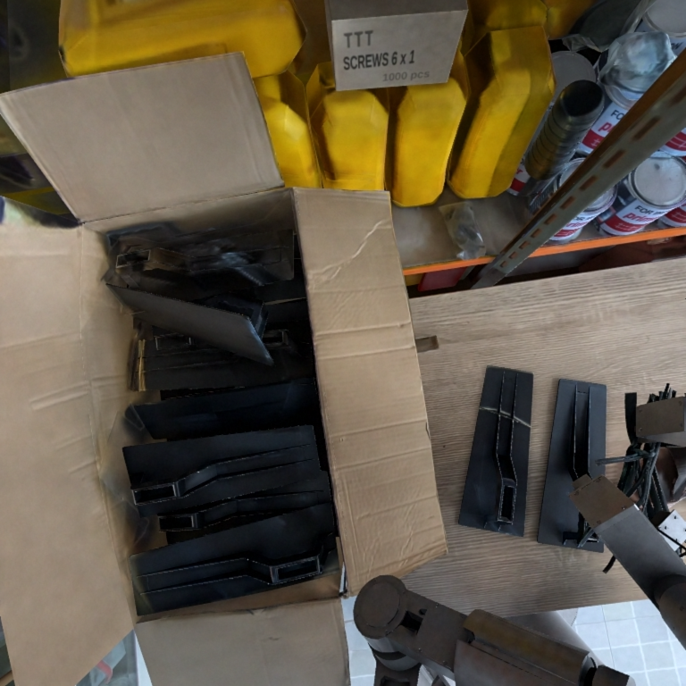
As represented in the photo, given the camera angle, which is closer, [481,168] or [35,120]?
[35,120]

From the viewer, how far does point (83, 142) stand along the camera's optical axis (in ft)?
1.721

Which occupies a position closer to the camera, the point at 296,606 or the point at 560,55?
the point at 296,606

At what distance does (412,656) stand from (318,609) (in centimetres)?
22.5

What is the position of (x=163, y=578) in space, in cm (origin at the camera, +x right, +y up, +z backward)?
(-26.5, -34.6, -59.5)

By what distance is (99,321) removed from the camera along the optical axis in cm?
62.8

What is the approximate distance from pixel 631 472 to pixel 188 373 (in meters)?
0.723

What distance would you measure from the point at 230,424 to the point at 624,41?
0.815 metres

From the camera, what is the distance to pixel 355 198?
2.074 ft

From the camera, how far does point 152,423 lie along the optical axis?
0.695m

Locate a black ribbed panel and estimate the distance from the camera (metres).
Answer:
[483, 489], 0.751 metres

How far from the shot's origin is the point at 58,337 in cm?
55.1

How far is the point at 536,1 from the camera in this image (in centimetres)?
55.9

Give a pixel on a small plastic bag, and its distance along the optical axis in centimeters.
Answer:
(475,246), 77.4 centimeters

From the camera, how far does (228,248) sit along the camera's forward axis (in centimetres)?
65.9

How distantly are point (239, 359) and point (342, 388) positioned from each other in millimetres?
199

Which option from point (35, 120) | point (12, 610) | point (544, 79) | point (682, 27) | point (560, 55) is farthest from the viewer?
point (560, 55)

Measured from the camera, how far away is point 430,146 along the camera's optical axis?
65.7 cm

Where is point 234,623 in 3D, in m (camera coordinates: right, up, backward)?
(-0.155, -0.401, -0.580)
